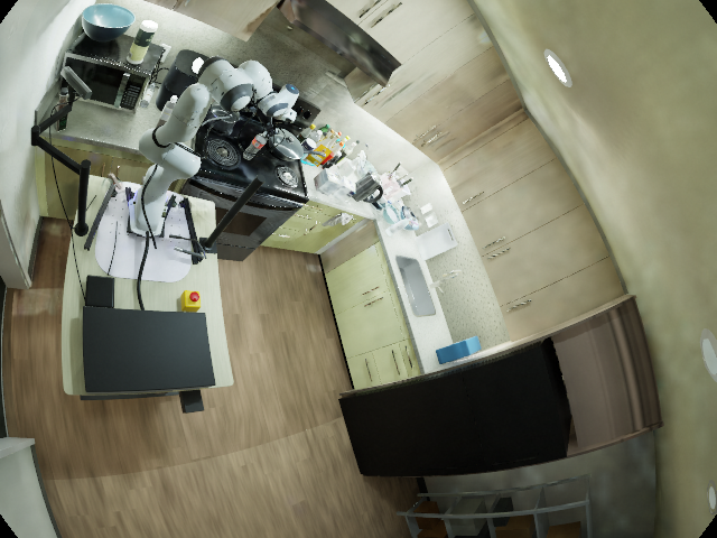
Prompt: How far back from the lens is the black air fryer located at (x=183, y=71)? In feet, please. Roughly is fine. Answer in JSON.
Response: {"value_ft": 4}

Prompt: Where along the depth axis is the cabinet door located at (x=365, y=281), counting from the camera? In feet, please. Roughly is fine. Answer in JSON.
Response: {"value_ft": 8}

Prompt: Tell me how far into the scene the surface at (x=455, y=223) sits, measured from the camera. In feet, please. Roughly is fine. Answer in JSON.
Response: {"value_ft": 9}

